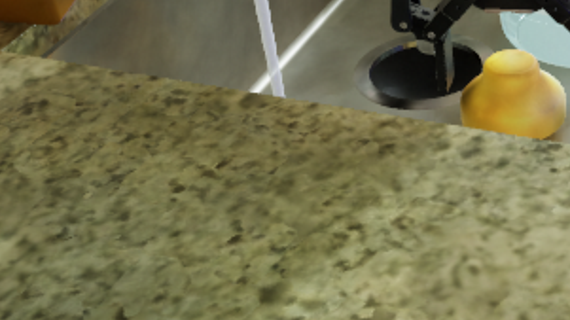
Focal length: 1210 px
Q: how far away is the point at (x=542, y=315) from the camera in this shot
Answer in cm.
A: 41.5 cm
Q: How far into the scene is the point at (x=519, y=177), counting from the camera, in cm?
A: 48.1 cm
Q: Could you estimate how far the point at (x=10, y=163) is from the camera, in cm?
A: 54.8 cm
